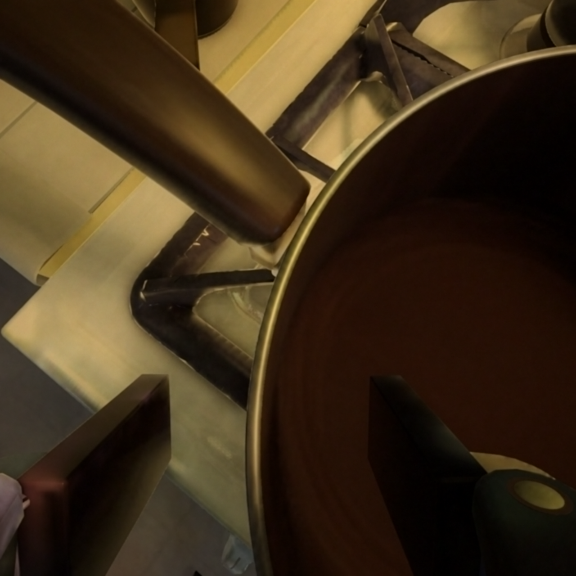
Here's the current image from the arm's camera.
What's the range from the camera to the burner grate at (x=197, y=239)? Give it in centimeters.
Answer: ~18 cm
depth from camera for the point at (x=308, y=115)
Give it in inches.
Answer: ~8 in
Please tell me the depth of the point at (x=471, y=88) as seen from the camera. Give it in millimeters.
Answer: ~85 mm
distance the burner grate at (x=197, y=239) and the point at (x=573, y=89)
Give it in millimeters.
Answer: ~160 mm
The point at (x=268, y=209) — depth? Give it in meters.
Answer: ~0.07 m
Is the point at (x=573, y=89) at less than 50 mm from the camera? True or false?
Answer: false
